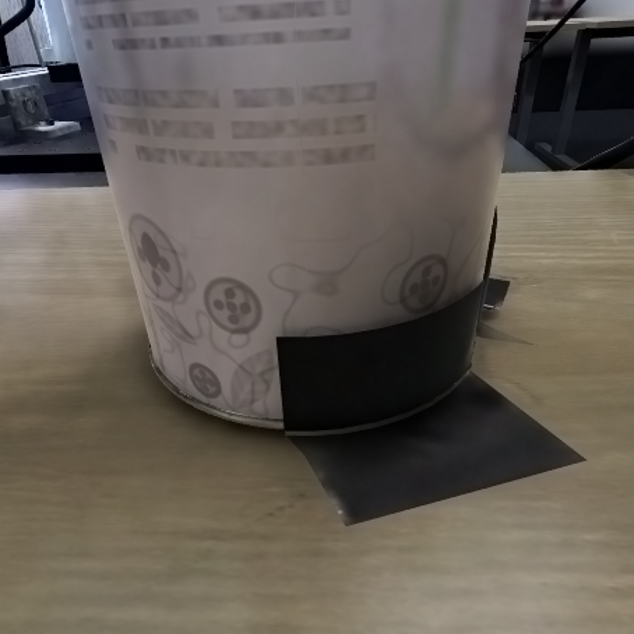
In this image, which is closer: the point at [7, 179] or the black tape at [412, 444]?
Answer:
The black tape at [412, 444]
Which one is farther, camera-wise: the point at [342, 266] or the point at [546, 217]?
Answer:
The point at [546, 217]
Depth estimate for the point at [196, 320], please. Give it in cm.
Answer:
10.0cm
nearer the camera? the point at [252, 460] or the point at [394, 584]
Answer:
The point at [394, 584]
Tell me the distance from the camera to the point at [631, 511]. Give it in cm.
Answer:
8.8cm
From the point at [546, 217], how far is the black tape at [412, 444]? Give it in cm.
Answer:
15.5cm
